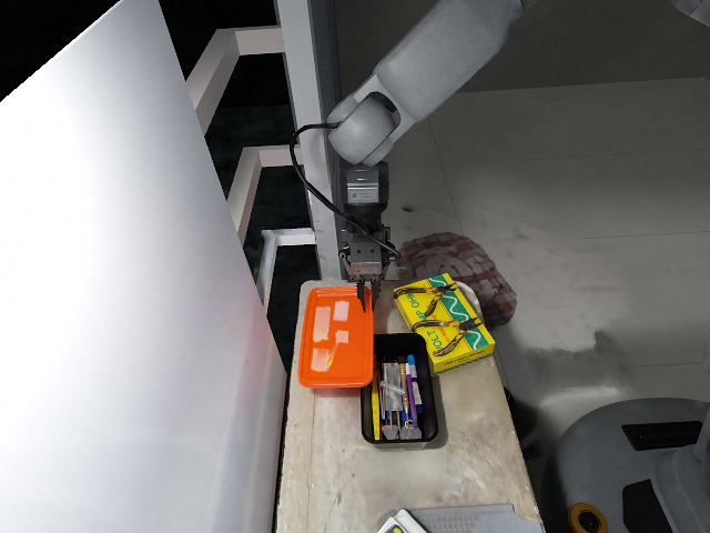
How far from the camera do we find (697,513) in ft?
2.630

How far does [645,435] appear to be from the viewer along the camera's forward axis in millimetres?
963

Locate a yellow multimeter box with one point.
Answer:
(478, 339)

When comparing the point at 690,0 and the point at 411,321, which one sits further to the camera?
the point at 411,321

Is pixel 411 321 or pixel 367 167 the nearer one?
pixel 367 167

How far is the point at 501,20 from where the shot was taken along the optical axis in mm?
530

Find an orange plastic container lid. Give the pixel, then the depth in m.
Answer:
(331,319), 0.759 m

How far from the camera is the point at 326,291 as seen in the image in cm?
79.9

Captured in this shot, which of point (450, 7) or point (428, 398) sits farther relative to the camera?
point (428, 398)

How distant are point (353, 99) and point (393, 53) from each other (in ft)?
0.257

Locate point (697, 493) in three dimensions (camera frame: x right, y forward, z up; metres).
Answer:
(0.641, 0.822, -0.425)

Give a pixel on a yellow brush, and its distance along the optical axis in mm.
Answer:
(376, 422), 708 mm

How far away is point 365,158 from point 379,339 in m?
0.327

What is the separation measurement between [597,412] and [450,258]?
0.843 m

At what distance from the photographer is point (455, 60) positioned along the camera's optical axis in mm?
552

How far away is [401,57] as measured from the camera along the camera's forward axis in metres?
0.557

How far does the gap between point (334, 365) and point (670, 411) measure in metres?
0.848

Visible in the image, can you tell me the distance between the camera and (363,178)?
1.932ft

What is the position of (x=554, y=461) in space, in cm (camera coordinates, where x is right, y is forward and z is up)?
(45.9, 101.2, -44.9)

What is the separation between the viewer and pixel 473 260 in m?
1.761
